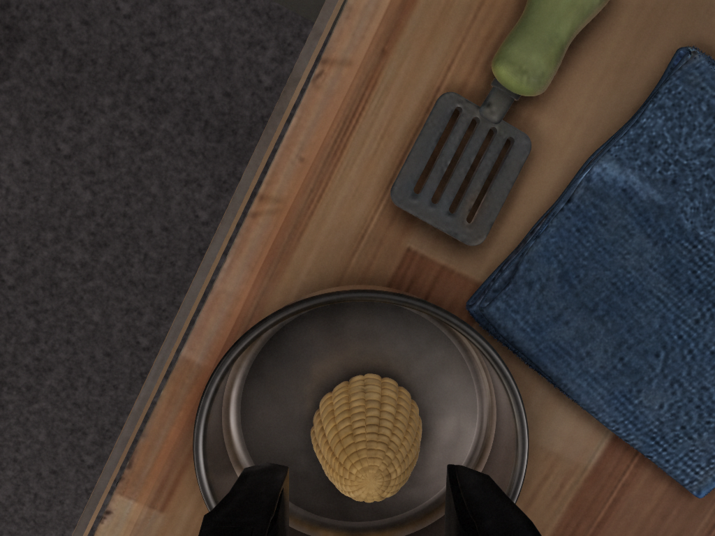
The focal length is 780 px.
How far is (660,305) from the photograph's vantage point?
0.24 meters

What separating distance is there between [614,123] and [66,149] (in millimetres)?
707

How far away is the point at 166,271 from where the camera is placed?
0.85 metres

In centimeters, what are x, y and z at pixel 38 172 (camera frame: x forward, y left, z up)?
(82.7, 34.0, 10.2)

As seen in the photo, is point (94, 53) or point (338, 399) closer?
point (338, 399)

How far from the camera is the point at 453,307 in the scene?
24.8cm

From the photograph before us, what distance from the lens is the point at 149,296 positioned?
86.0 centimetres

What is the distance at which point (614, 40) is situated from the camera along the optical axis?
23.1 cm

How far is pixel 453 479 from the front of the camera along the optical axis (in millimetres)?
193

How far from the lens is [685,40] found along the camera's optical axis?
0.23 meters

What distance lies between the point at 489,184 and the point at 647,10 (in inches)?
2.70

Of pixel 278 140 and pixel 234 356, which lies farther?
pixel 278 140

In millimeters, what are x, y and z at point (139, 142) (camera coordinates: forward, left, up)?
(823, 232, 134)

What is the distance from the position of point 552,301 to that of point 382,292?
0.06m

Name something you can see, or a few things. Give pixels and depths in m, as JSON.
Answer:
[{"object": "slotted spatula", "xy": [533, 32], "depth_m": 0.212}]

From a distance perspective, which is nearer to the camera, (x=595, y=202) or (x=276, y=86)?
(x=595, y=202)

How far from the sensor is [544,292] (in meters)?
0.24

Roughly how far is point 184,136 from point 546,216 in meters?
0.65
